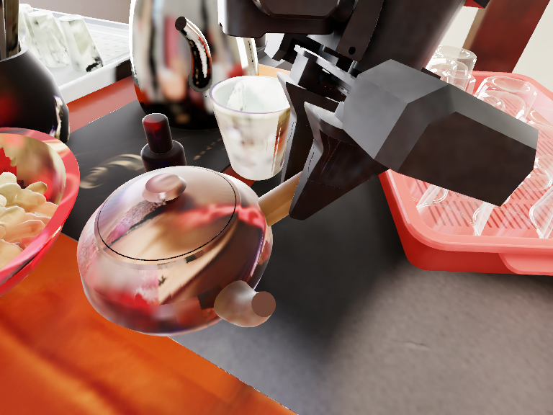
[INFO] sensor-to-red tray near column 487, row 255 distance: 22.9 cm
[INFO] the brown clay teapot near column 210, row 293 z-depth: 16.8 cm
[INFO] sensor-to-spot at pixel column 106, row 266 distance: 16.8 cm
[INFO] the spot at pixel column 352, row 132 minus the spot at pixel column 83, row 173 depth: -20.6 cm
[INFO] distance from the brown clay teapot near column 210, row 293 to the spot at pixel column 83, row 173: 23.1 cm
